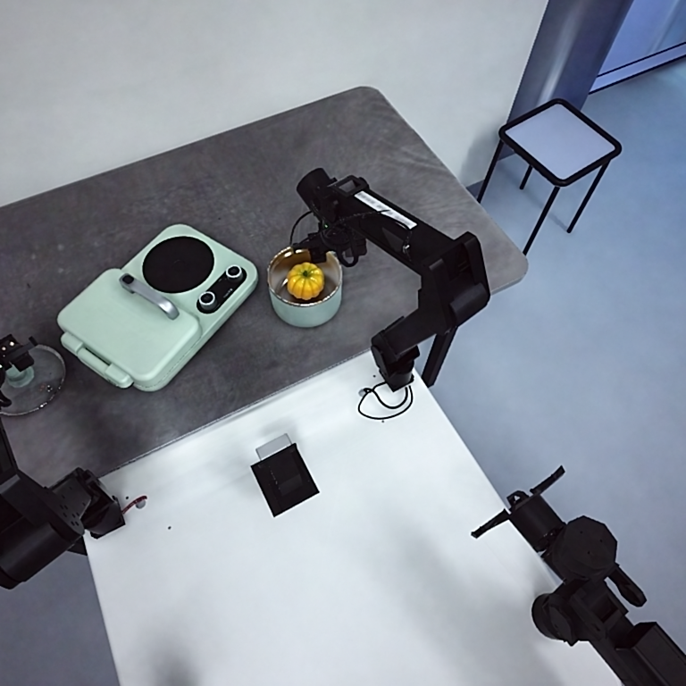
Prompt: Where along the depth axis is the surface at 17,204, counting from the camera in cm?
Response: Around 126.7 centimetres.

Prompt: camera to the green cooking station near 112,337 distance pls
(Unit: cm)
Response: Around 99.0 centimetres.

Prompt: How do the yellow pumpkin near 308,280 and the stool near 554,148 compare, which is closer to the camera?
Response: The yellow pumpkin.

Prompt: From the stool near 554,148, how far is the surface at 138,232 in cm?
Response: Around 145.4 centimetres.

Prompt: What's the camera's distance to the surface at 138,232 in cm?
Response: Around 122.8 centimetres.

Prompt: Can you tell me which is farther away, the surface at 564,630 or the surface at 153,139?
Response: The surface at 153,139.

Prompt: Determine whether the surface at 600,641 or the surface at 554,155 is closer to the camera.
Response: The surface at 600,641.

